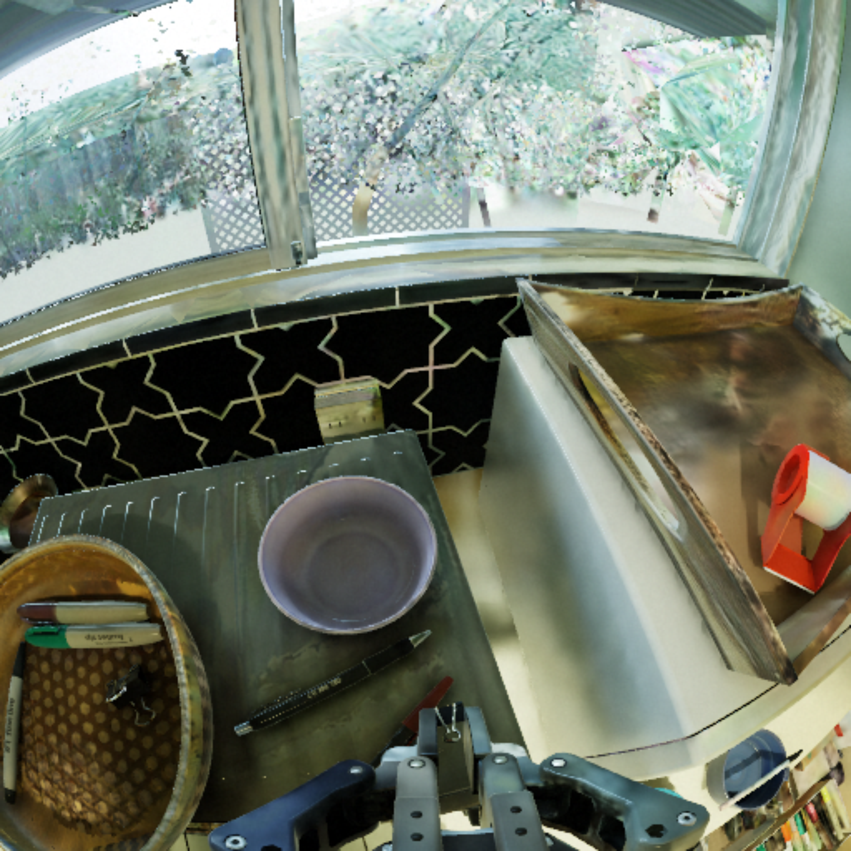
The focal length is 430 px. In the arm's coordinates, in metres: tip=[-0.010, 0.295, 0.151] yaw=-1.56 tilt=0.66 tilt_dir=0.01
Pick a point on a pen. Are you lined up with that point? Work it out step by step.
Pen: at (321, 692)
Where the gripper would land, going straight down: (444, 738)
Gap right in the picture: about -0.075 m
Gap up in the picture: about 0.026 m
Picture right, in the arm's axes = (cos(yaw), sin(yaw)) = (cos(-1.56), sin(-1.56)) = (0.011, -1.000)
Picture up, in the arm's axes = (-sin(yaw), cos(yaw)) = (1.000, 0.011)
Move = gap right * picture right + gap up * picture up = -0.075 * (0.011, -1.000) + 0.026 * (1.000, 0.011) = (0.025, 0.075) m
Target = tip + move = (-0.010, 0.295) + (0.025, 0.075) = (0.015, 0.370) m
Distance to move = sqrt(0.025^2 + 0.075^2) = 0.079 m
Lined up (within 0.02 m)? 0.079 >= 0.02, so no
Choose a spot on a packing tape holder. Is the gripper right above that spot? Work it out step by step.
Packing tape holder: at (818, 477)
Where the gripper would land, going straight down: (444, 738)
Gap right in the picture: about 0.253 m
Gap up in the picture: about 0.101 m
Picture right, in the arm's axes = (cos(yaw), sin(yaw)) = (cos(-1.56), sin(-1.56)) = (0.011, -1.000)
Picture up, in the arm's axes = (-sin(yaw), cos(yaw)) = (1.000, 0.011)
Move = gap right * picture right + gap up * picture up = 0.253 * (0.011, -1.000) + 0.101 * (1.000, 0.011) = (0.104, -0.252) m
Target = tip + move = (-0.010, 0.295) + (0.104, -0.252) = (0.094, 0.043) m
Distance to move = sqrt(0.104^2 + (-0.252)^2) = 0.273 m
Lined up (within 0.02 m)? 0.273 >= 0.02, so no
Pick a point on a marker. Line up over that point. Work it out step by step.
Marker: at (88, 614)
Where the gripper would land, going straight down: (444, 738)
Gap right in the picture: about -0.258 m
Gap up in the picture: about 0.047 m
Picture right, in the arm's axes = (cos(yaw), sin(yaw)) = (cos(-1.56), sin(-1.56)) = (0.011, -1.000)
Picture up, in the arm's axes = (-sin(yaw), cos(yaw)) = (1.000, 0.011)
Move = gap right * picture right + gap up * picture up = -0.258 * (0.011, -1.000) + 0.047 * (1.000, 0.011) = (0.044, 0.259) m
Target = tip + move = (-0.010, 0.295) + (0.044, 0.259) = (0.034, 0.554) m
Distance to move = sqrt(0.044^2 + 0.259^2) = 0.263 m
Lined up to begin with (within 0.02 m)? 0.263 >= 0.02, so no
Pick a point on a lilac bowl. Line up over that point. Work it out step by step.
Lilac bowl: at (349, 572)
Where the gripper would land, going straight down: (444, 738)
Gap right in the picture: about -0.065 m
Gap up in the picture: about 0.116 m
Picture right, in the arm's axes = (cos(yaw), sin(yaw)) = (cos(-1.56), sin(-1.56)) = (0.011, -1.000)
Picture up, in the arm's axes = (-sin(yaw), cos(yaw)) = (1.000, 0.011)
Move = gap right * picture right + gap up * picture up = -0.065 * (0.011, -1.000) + 0.116 * (1.000, 0.011) = (0.115, 0.066) m
Target = tip + move = (-0.010, 0.295) + (0.115, 0.066) = (0.105, 0.361) m
Distance to move = sqrt(0.115^2 + 0.066^2) = 0.133 m
Lined up to begin with (within 0.02 m)? 0.133 >= 0.02, so no
